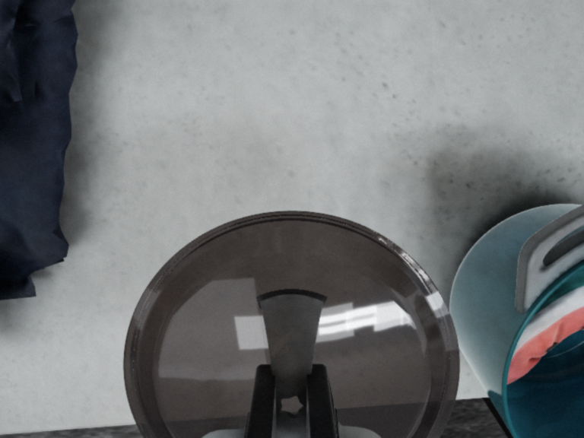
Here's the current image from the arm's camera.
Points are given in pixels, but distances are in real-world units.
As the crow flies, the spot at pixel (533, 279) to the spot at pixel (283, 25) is 16.2 cm.
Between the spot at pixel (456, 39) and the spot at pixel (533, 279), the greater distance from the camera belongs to the spot at pixel (456, 39).
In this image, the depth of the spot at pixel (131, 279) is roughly 24.6 cm.
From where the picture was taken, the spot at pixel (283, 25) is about 21.2 cm away.
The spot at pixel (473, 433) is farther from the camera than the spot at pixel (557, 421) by 105.7 cm.
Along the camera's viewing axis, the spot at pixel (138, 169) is 23.1 cm out.
